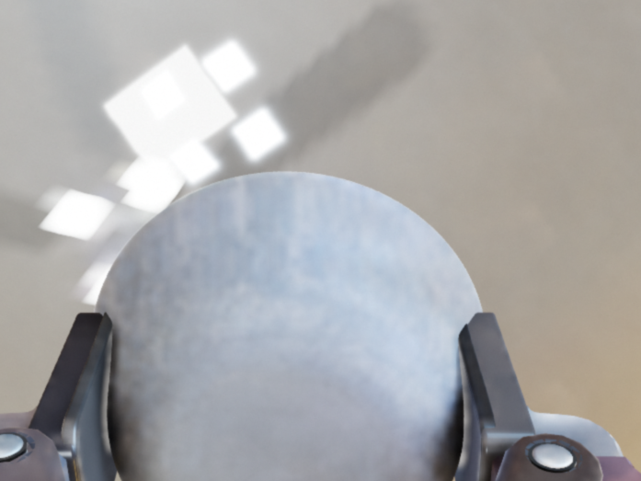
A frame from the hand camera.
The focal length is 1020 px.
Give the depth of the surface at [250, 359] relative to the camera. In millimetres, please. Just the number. 137
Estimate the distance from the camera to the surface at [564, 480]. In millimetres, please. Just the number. 120
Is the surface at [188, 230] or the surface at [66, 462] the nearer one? surface at [66, 462]
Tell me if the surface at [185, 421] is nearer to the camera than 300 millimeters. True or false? true
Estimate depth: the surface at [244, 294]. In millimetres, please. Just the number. 139
